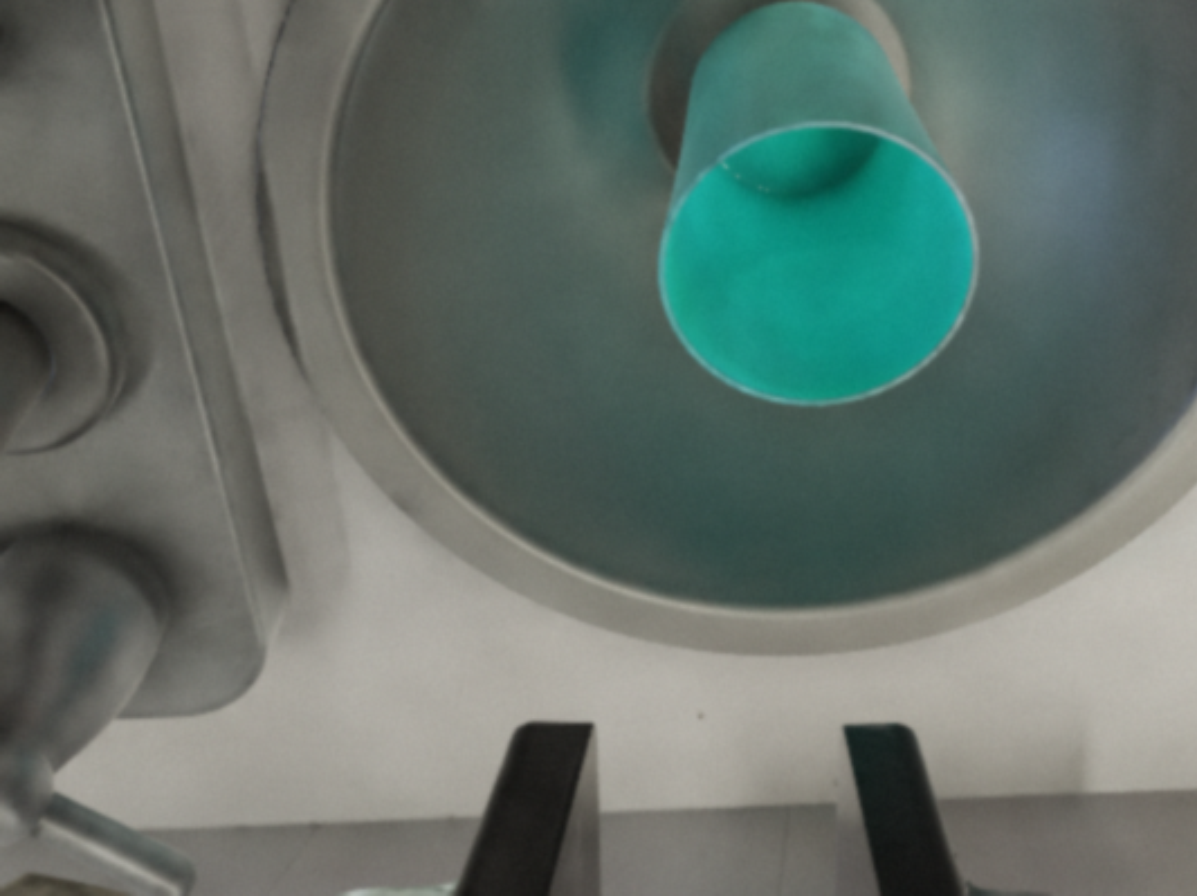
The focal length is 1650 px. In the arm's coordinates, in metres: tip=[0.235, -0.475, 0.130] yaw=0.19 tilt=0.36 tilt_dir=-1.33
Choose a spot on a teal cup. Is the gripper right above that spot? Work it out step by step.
Teal cup: pixel (838, 209)
Where the gripper would land: (698, 99)
Error right in the picture: about 0.026 m
Error up in the picture: about -0.023 m
Picture right, in the arm's axes = (cos(yaw), sin(yaw)) = (cos(0.19), sin(0.19)) = (0.982, 0.189)
Picture up, in the arm's axes = (-sin(yaw), cos(yaw)) = (-0.189, 0.982)
Move = error right * picture right + error up * picture up = 0.026 * (0.982, 0.189) + (-0.023) * (-0.189, 0.982) = (0.030, -0.018) m
New position = tip + move = (0.235, -0.475) + (0.030, -0.018) = (0.265, -0.493) m
Distance to move = sqrt(0.030^2 + (-0.018)^2) = 0.035 m
Lined up (within 0.02 m)? 0.035 >= 0.02, so no
